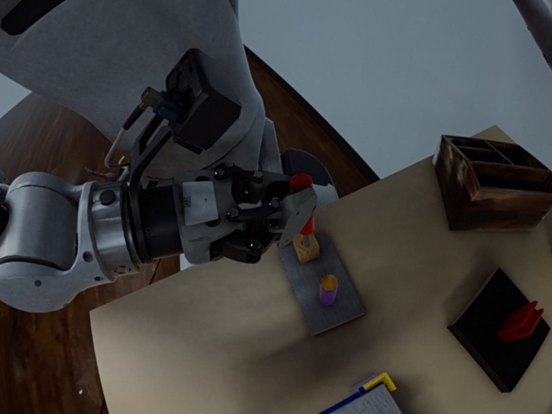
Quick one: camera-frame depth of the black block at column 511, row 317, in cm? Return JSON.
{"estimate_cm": 26.9}
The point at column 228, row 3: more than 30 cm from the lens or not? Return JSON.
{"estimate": false}
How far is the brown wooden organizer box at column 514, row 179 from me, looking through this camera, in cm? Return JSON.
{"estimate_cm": 34.2}
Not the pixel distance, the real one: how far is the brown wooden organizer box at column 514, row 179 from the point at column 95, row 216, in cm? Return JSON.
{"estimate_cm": 55.8}
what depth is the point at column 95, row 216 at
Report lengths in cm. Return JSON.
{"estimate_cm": 16.0}
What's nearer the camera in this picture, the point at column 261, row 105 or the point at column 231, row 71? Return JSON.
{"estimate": "point at column 231, row 71"}
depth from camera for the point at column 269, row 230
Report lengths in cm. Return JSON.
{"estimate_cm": 21.5}
